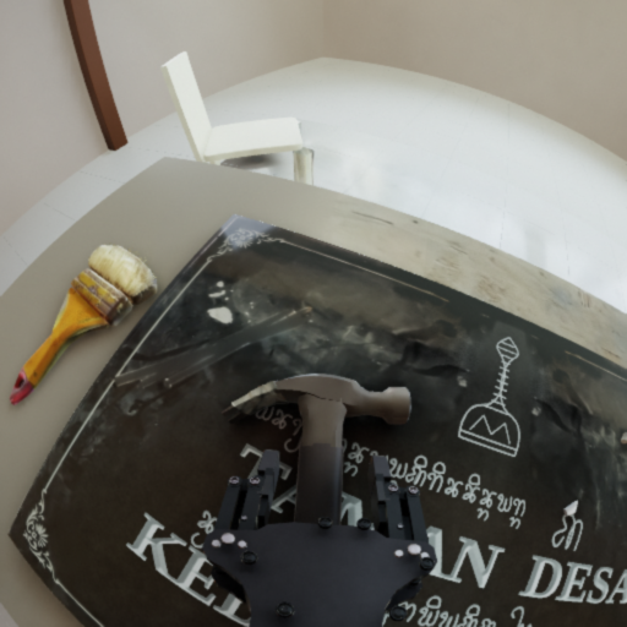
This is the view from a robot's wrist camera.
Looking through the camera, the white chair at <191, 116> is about 100.6 centimetres away.
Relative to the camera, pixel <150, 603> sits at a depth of 13.4 centimetres.
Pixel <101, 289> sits 29.3 centimetres from the camera.
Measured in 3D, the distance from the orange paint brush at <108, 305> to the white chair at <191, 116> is 106.4 centimetres.
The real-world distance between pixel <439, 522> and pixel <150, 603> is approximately 20.5 centimetres.
